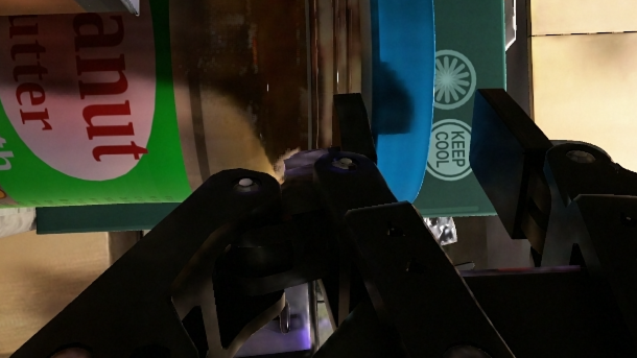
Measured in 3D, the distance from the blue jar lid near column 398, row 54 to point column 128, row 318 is 107 millimeters.
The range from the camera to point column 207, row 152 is 193 millimeters.
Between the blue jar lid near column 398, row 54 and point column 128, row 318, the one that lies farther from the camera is the blue jar lid near column 398, row 54.
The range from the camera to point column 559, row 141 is 144 millimeters.
